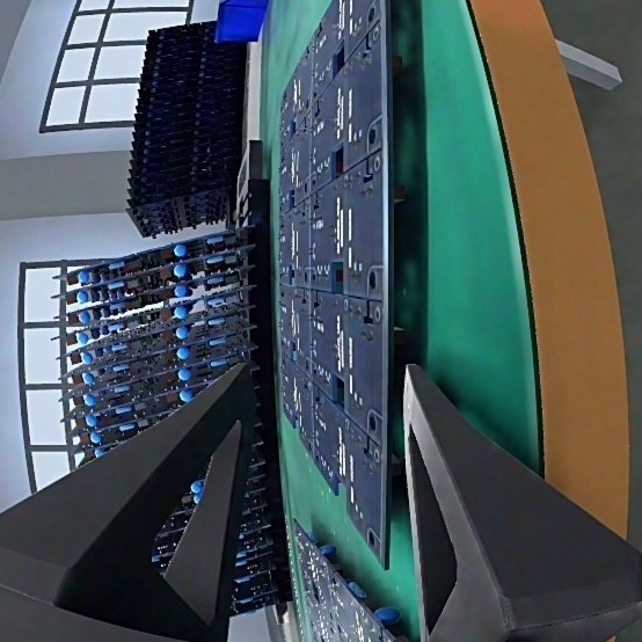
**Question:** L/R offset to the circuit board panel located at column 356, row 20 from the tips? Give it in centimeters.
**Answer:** 0.7 to the right

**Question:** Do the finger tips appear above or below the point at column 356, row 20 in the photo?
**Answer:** below

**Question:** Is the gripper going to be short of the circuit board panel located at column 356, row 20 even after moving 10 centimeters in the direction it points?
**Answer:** no

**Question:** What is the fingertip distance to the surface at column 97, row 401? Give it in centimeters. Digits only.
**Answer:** 31.5

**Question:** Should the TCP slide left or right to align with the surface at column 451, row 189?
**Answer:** right

